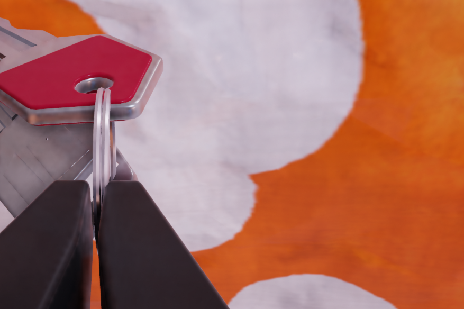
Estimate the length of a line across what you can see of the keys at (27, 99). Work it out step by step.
True size ≈ 2.7 cm
Edges: (3, 204), (44, 30)
Size in the image = √((44 − 3)² + (204 − 30)²) = 179 px
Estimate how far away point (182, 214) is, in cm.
21.7
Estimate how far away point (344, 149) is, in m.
0.184
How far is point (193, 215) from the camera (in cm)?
21.7
